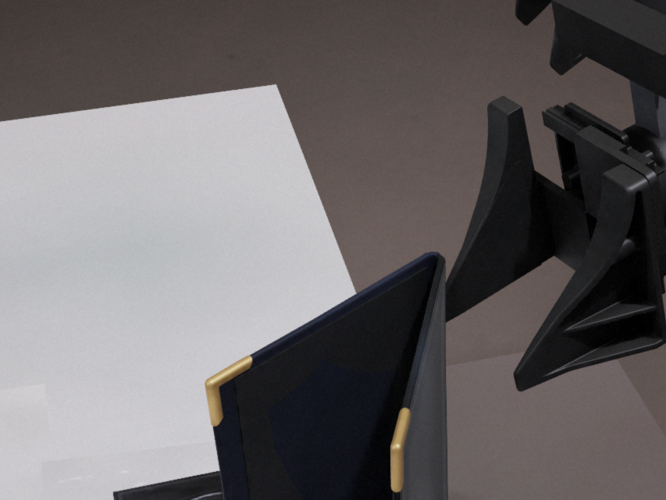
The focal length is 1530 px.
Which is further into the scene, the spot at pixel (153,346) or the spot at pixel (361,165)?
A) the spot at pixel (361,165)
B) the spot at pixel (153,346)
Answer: A
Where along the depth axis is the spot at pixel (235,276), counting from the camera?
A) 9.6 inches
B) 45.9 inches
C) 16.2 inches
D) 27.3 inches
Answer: B
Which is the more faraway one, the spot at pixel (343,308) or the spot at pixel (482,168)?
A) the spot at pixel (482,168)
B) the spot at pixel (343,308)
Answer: A
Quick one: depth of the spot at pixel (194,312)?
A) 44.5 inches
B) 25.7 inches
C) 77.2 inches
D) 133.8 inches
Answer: A
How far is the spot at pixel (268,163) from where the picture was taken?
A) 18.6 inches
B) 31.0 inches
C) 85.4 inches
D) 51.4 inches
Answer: D
